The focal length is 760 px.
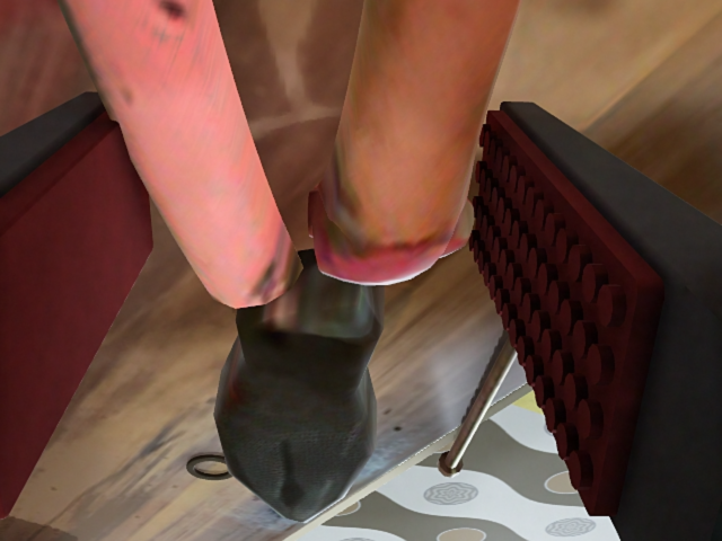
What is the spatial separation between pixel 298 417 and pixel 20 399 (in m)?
0.08

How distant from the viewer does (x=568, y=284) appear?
6.8 cm

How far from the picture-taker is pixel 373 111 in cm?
8.8

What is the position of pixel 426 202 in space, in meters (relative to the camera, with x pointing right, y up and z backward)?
(0.008, 0.009, -0.096)

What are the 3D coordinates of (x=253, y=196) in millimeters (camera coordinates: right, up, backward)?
(-14, 10, -101)

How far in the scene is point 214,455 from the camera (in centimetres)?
26.0

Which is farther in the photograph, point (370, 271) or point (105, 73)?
point (370, 271)

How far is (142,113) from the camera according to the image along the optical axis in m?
0.09

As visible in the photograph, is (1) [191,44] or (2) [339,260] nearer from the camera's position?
(1) [191,44]

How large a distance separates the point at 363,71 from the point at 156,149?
0.03 meters

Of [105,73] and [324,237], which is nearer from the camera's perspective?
[105,73]

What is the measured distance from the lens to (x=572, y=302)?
65 mm

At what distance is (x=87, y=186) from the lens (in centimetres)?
7.9

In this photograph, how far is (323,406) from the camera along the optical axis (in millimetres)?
138

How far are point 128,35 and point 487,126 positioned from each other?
0.05 m

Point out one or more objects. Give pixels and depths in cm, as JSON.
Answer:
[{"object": "small washer ring", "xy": [210, 477], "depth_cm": 27.1}, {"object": "long brass bolt", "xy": [469, 427], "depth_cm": 24.1}]

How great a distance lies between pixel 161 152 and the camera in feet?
0.30
